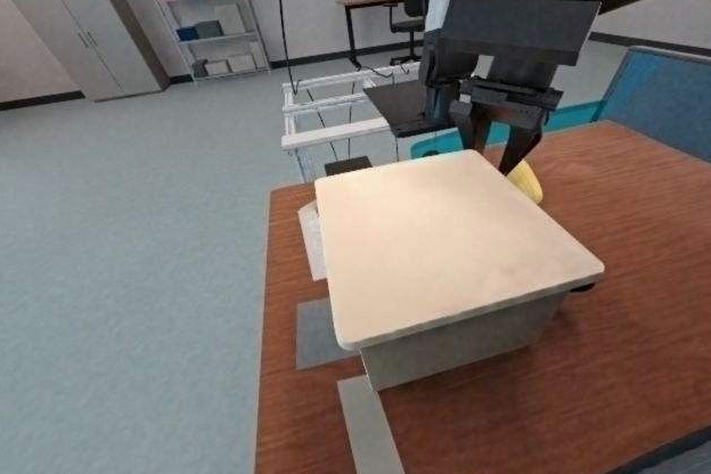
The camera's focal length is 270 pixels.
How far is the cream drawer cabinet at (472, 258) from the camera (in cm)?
16.1
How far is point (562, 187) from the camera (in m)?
0.366
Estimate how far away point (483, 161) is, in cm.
23.8
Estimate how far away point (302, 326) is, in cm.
24.8
